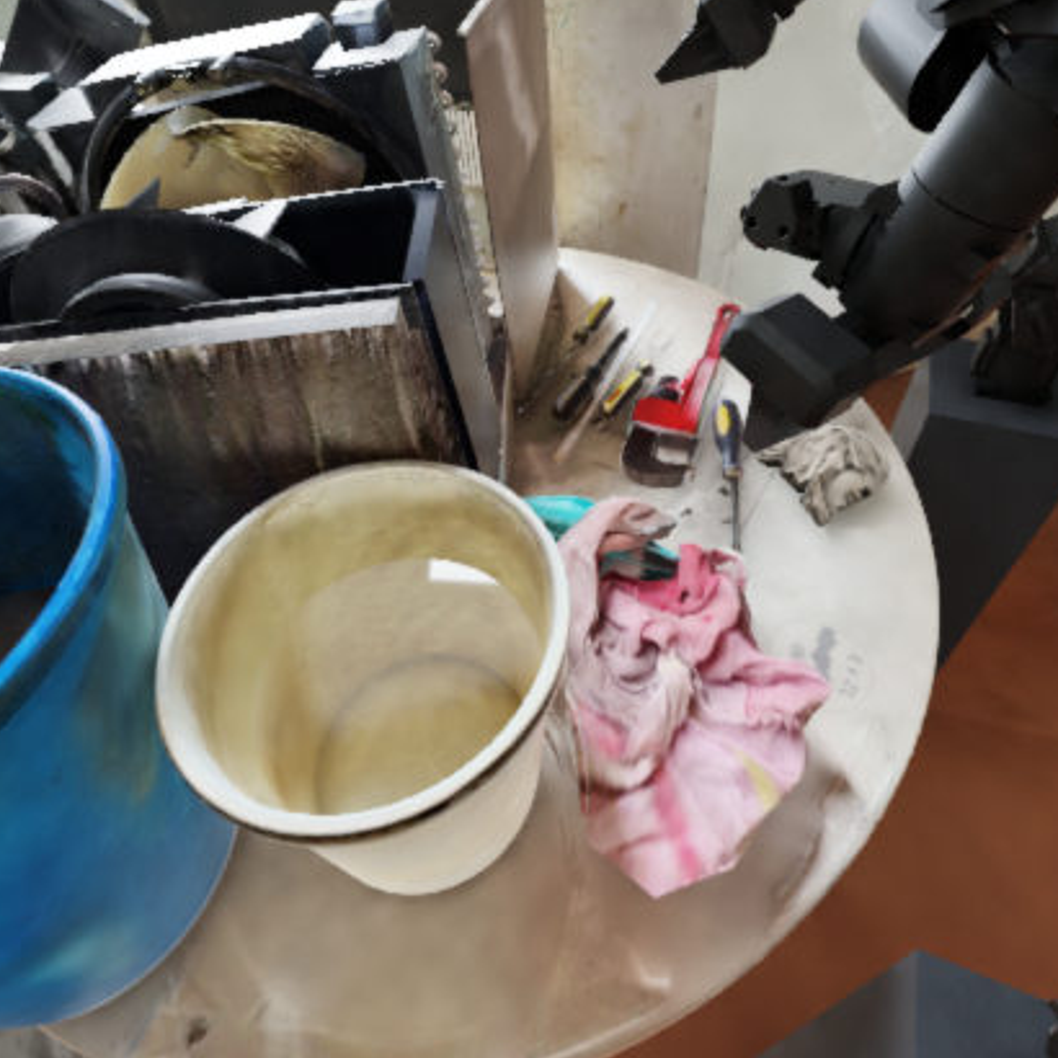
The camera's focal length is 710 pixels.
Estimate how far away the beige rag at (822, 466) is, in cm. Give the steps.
Real span ≈ 7.5 cm
Opposite edges: (793, 487), (868, 436)
Apparent span = sqrt((868 - 793)^2 + (487 - 436)^2) = 91 px
Distance from the camera = focal length * real span / apparent span = 710 * 7.5 / 91 = 58.5 cm
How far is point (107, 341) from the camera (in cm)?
38.7
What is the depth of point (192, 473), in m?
0.432
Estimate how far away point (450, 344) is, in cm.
43.8
